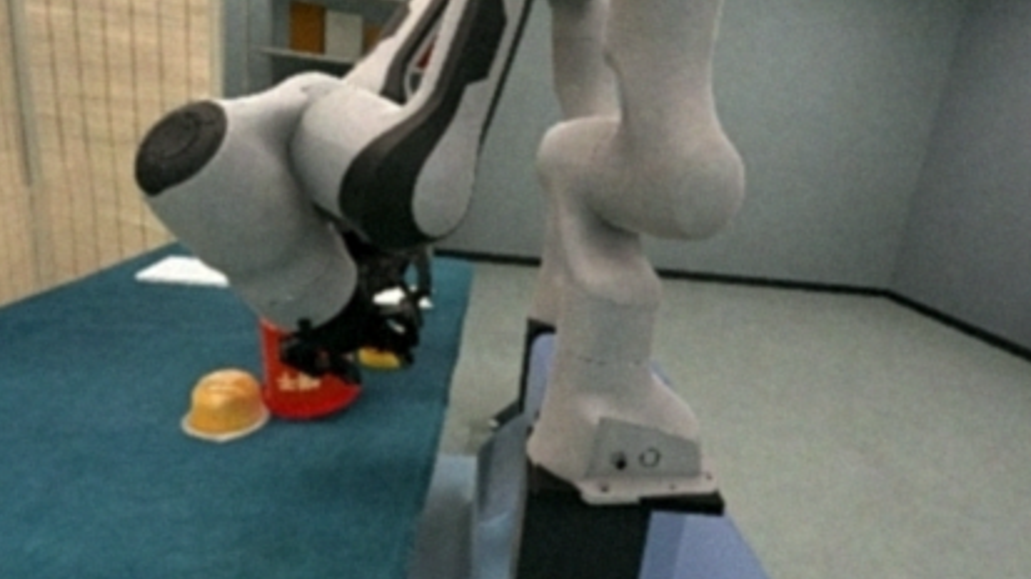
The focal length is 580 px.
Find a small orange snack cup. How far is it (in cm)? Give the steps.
Position in the image: (223, 418)
Edges: (182, 417), (259, 395)
Apparent size = √((259 − 182)² + (417 − 395)²) = 80 px
Real size ≈ 9.7 cm
Distance = focal length × real size / apparent size = 580 × 9.7 / 80 = 70.3 cm
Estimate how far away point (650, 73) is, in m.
0.530
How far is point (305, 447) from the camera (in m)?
0.650
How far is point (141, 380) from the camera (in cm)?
74.8
